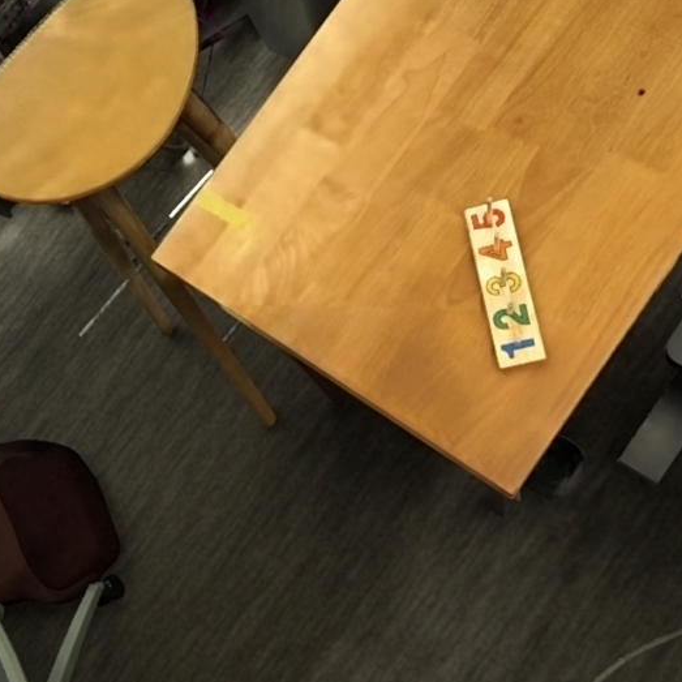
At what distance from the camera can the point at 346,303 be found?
0.893 meters

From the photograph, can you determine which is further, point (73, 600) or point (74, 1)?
point (73, 600)

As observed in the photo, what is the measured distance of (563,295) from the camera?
829 mm

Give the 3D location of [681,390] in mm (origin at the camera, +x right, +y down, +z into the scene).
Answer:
(711, 109, 1381)

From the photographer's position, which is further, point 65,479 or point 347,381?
point 65,479

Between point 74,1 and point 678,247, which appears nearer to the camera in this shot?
point 678,247

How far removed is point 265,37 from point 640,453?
1519mm

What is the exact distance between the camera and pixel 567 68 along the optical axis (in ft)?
3.081

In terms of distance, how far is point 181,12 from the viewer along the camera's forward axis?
1.056 m

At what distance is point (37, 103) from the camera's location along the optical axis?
1.108m

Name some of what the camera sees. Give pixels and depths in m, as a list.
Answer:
- wooden peg holder (519, 313): 0.821 m
- stool (102, 94): 1.080 m

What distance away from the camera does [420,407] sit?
819 millimetres

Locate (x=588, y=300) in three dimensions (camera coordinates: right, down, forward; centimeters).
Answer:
(29.9, -4.3, 81.9)

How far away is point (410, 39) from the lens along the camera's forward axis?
1014 mm

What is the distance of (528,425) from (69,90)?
0.847 meters

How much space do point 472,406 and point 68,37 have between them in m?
0.857

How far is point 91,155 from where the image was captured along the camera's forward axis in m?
1.038

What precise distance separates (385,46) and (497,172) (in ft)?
0.858
